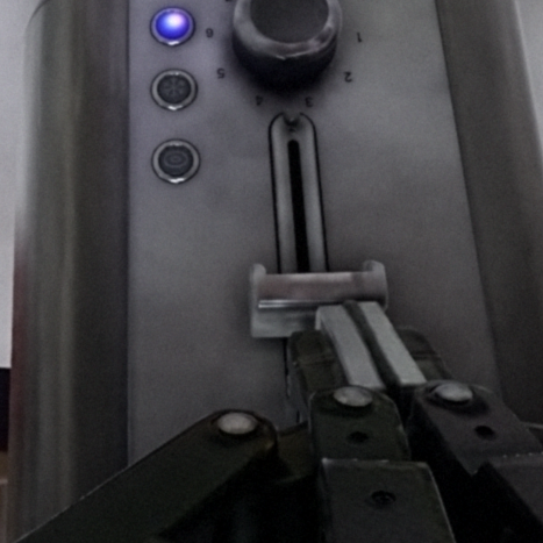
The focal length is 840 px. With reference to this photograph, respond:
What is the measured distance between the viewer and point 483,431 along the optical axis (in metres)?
0.121

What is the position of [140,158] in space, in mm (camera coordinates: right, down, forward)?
(-32, -27, 199)

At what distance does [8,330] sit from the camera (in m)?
0.567

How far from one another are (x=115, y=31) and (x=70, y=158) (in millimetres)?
36

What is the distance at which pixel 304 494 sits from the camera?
11.8cm

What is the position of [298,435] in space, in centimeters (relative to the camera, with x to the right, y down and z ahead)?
(0.4, 2.4, 12.7)

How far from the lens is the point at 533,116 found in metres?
0.226

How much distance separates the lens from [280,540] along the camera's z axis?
11.9 centimetres

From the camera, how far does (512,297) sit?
199 millimetres

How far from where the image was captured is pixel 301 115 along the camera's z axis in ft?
0.673

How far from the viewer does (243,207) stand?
0.198m

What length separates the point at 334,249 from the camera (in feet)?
0.644

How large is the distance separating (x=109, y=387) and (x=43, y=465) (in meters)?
0.024

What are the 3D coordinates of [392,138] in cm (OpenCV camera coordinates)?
(2.9, -3.3, 20.6)

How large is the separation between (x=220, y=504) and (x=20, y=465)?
0.338ft

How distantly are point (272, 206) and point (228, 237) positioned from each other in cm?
1.3
